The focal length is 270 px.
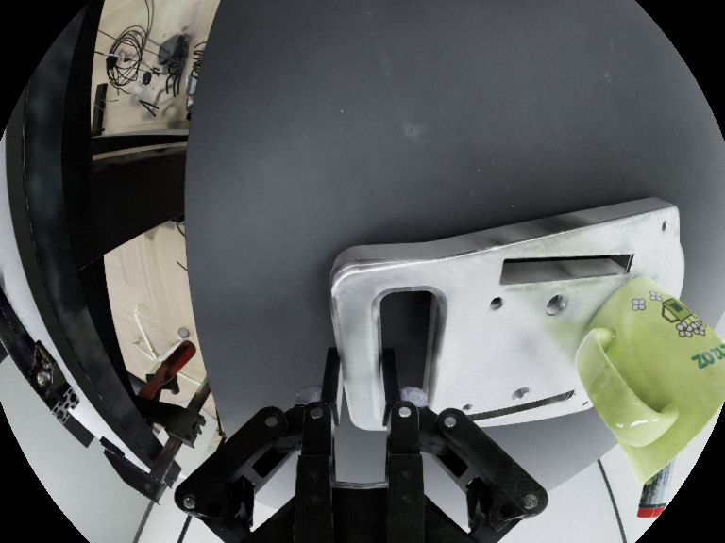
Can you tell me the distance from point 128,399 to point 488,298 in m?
0.279

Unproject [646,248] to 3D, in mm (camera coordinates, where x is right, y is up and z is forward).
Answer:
(167, 14, 91)

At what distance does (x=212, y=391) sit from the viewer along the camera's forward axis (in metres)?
0.218

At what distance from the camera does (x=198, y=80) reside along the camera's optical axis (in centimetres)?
9.8

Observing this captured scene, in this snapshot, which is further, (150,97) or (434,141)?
(150,97)

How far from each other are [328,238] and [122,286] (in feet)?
6.042

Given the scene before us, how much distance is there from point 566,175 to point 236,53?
185 mm

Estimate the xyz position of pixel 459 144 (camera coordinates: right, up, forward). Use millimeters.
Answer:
(45, 59, 108)

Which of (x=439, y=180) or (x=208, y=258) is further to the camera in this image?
(x=208, y=258)

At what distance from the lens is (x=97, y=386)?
0.111m

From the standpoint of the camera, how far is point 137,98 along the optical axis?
0.701 metres

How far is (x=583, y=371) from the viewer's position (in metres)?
0.081

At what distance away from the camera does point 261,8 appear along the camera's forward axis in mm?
80

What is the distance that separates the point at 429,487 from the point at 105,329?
46.2 cm

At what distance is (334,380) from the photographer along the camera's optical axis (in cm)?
11.4

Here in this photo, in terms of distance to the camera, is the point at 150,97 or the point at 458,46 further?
the point at 150,97

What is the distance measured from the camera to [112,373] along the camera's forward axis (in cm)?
12.9
